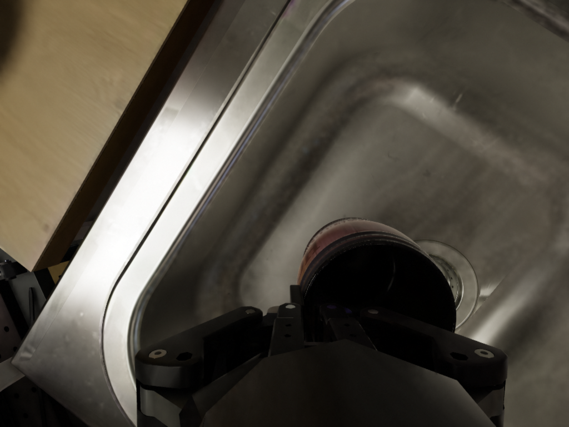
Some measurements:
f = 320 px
Question: From where the camera stands, is the surface at (453, 117) or the surface at (91, 75) closer?
Answer: surface at (91, 75)

Question: Of the surface at (391, 123) and the surface at (333, 291), is the latter farther from the camera?
Answer: no

Question: Camera-to-surface at (532, 410) range in metres? Number only.
Answer: 0.290

Question: Give me the direct distance from the surface at (333, 291) to the surface at (564, 417). Measure in metres. Number only.
Answer: 0.216

